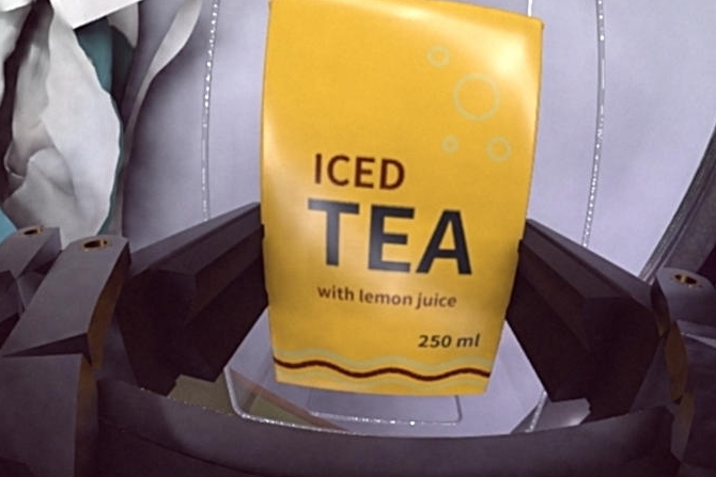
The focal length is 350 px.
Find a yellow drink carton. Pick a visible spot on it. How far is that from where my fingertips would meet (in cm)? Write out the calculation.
Where the fingertips would meet: at (390, 242), depth ≈ 10.8 cm
Yellow drink carton: at (395, 104), depth ≈ 7.2 cm
Forward = object depth − fingertip depth = 7.2 − 10.8 = -3.6 cm
Right of the fingertips ≈ 0.1 cm
Down from the fingertips ≈ -3.3 cm
Total distance = √(forward² + right² + down²) = √((-3.6)² + 0.1² + (-3.3)²) = 4.9 cm
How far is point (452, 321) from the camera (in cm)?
8.4
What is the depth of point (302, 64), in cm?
7.0
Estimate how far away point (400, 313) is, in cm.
8.3
